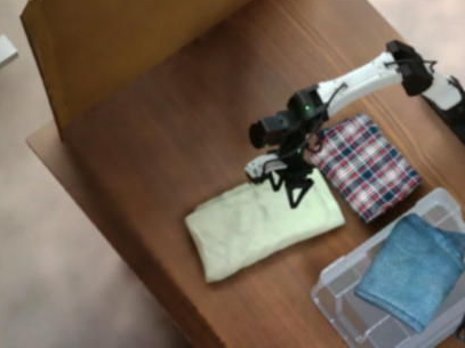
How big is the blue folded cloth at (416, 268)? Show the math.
Physical size ≈ 18.0 cm
Edges: (381, 246), (451, 290)
Size in pixels = √((451 − 381)² + (290 − 246)²) = 83 px
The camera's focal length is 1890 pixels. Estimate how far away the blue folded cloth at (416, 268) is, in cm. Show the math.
Distance = focal length × physical size ÷ size in pixels = 1890 × 18.0 ÷ 83 = 409.9 cm
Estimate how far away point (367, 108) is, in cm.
447.9
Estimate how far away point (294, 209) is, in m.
4.327
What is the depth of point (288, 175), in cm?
406.4
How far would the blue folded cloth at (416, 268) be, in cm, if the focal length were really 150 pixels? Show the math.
Distance = focal length × physical size ÷ size in pixels = 150 × 18.0 ÷ 83 = 32.5 cm
